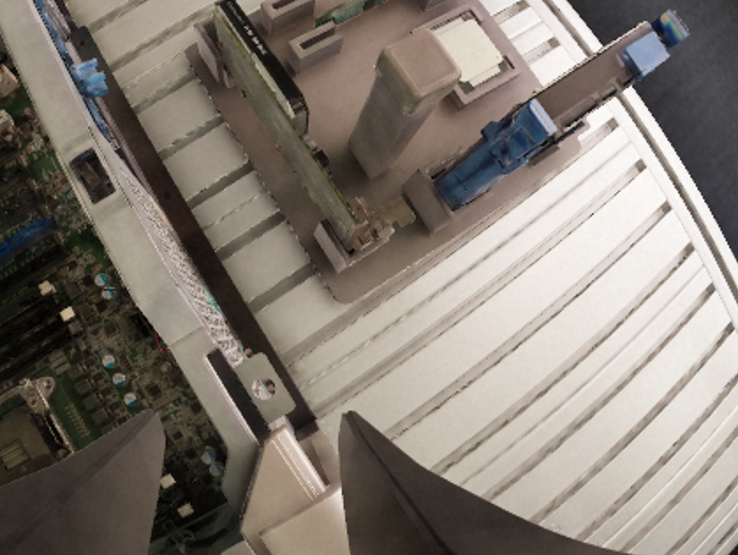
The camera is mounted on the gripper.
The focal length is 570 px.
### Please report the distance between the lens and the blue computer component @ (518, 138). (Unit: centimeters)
approximately 23.7 centimeters

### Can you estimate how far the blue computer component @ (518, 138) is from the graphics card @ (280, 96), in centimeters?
approximately 12.7 centimeters

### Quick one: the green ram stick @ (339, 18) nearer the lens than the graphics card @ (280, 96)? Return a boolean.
false

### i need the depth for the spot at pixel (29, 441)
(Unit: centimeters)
approximately 29.8 centimeters

